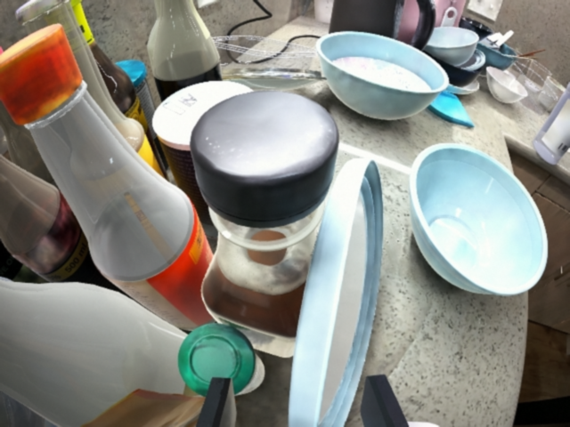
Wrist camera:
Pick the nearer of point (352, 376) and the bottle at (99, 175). The bottle at (99, 175), it seems.
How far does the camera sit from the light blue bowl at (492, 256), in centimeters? The depth is 27.0 centimeters.
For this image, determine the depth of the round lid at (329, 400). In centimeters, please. Looks like 16.1 centimeters.
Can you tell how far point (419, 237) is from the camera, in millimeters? About 237 millimeters.
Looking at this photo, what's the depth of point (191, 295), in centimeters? It's about 17.0 centimeters away.
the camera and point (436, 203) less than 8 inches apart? No
